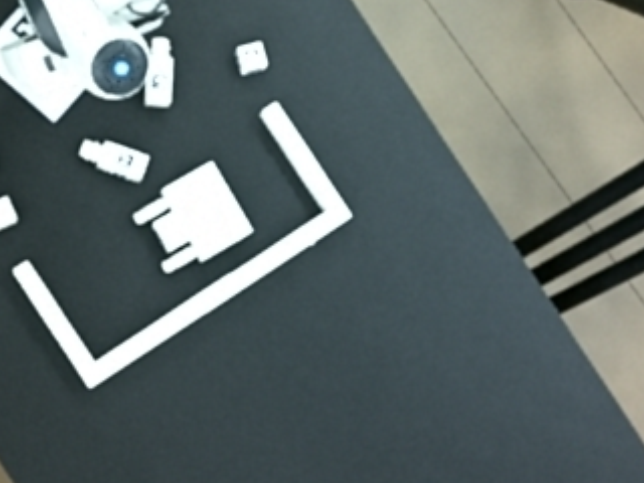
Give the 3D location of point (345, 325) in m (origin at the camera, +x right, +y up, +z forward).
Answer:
(0.029, -0.106, 2.458)

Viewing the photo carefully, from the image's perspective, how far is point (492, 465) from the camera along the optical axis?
2466 mm

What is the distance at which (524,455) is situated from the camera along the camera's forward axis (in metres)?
2.474

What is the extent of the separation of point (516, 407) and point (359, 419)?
0.204 m

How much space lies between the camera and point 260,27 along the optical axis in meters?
2.483

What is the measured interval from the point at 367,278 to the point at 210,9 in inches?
15.70

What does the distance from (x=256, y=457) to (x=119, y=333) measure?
23.2cm

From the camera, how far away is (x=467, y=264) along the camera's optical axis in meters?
2.490

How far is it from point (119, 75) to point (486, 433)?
2.247 feet

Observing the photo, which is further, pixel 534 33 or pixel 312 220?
pixel 534 33

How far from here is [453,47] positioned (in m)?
3.281

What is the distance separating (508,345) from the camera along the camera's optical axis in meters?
2.486

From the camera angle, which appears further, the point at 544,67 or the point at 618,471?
the point at 544,67

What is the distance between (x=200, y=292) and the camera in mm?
2435

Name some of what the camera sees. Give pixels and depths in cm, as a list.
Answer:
- white pegged block (202, 210): 241.5 cm

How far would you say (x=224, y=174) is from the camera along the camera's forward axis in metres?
2.456

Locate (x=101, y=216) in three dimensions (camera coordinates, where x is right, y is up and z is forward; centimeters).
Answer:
(-27.6, 3.2, 242.7)
